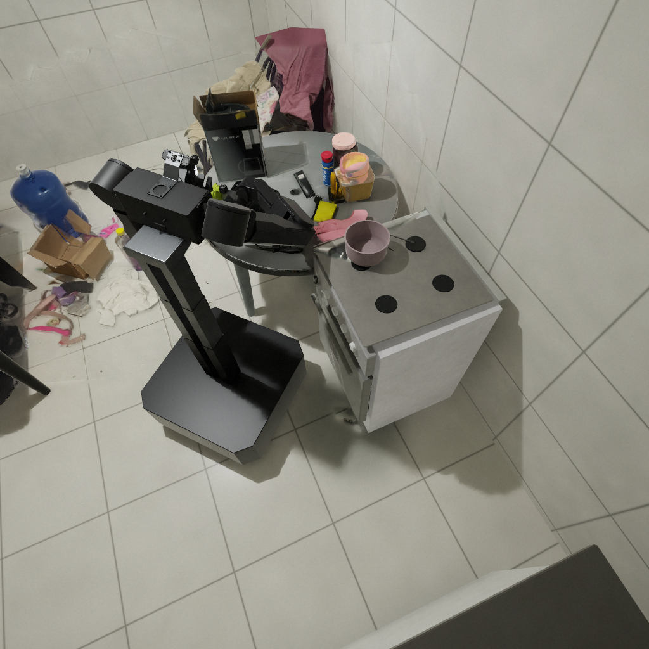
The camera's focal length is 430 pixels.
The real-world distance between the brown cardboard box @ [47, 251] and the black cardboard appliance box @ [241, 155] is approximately one hundred fifty-five centimetres.
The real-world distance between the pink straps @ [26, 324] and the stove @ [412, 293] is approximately two hundred twenty-seven centimetres.
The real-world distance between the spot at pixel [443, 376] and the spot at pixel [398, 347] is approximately fifty-one centimetres.
